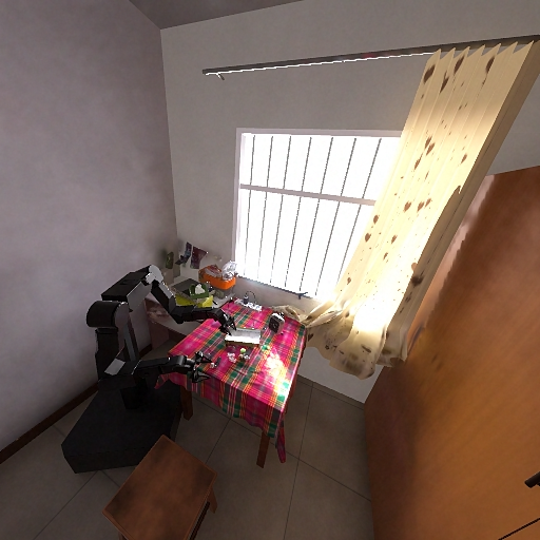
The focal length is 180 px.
<question>Distance from camera: which is greater, pixel <141, 355> or pixel <84, 122>?
A. pixel <84, 122> B. pixel <141, 355></question>
<answer>B</answer>
<question>What distance separates the patterned flat carton at <176, 287> from the camera?
A. 2.85 metres B. 1.71 metres</question>
<answer>B</answer>
<question>Looking at this photo, what's the depth of pixel <75, 117>?
A. 0.67 metres B. 1.08 metres C. 0.26 metres D. 0.42 metres</question>
<answer>B</answer>
